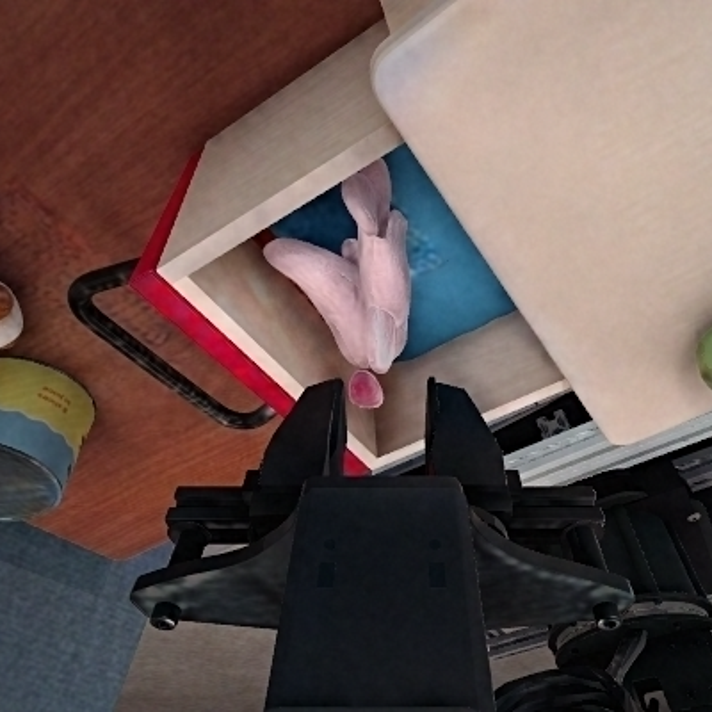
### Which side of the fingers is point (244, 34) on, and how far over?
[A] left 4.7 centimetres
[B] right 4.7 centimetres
A

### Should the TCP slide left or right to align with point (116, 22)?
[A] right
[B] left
B

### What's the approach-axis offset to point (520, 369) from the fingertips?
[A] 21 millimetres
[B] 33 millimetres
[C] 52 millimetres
B

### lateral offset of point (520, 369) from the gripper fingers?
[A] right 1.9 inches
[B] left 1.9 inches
A

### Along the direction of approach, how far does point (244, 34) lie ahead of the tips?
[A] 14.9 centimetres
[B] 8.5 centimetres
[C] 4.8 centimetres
B

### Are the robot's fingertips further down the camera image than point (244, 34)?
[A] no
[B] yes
B

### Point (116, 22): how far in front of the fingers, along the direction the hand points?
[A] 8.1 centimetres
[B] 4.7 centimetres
A

